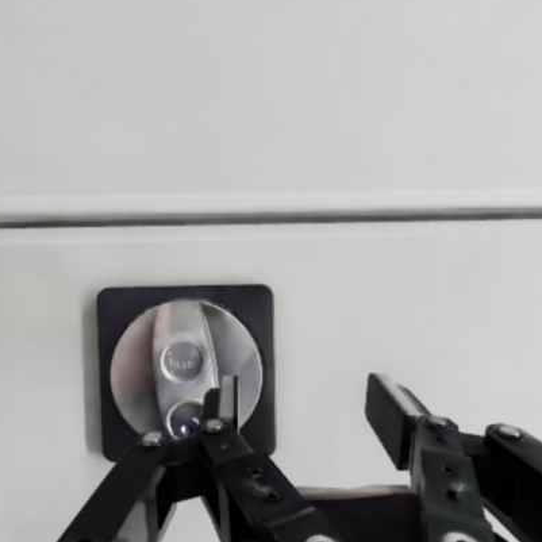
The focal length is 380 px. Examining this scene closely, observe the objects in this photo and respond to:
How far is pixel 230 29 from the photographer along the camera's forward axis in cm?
20.2

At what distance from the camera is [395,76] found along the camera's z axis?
0.684ft

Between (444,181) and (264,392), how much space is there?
0.454 feet

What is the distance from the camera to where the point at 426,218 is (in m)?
0.224

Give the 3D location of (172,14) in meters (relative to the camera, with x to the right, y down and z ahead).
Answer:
(-0.049, -0.122, 0.199)

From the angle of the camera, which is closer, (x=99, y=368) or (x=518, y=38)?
(x=99, y=368)

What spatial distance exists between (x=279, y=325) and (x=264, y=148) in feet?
0.288

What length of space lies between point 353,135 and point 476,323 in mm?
114

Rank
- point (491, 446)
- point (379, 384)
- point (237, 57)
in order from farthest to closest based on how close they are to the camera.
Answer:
point (237, 57)
point (379, 384)
point (491, 446)

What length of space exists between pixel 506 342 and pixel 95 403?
0.212 meters

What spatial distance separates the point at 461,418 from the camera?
19.8 cm

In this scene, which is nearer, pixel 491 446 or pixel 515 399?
pixel 491 446

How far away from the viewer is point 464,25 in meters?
0.214

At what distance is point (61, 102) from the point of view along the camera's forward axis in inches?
7.45

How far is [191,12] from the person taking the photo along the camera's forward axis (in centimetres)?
20.0

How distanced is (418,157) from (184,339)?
0.480 feet

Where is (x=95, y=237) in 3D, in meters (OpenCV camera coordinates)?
(-0.088, -0.015, 0.186)

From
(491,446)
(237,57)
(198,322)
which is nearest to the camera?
(491,446)

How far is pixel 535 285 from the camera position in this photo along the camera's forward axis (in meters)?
0.208

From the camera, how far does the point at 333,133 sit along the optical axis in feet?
0.664

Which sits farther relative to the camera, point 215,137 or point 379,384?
point 215,137

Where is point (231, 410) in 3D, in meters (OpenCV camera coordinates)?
(-0.014, 0.049, 0.127)

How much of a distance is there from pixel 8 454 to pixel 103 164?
152mm
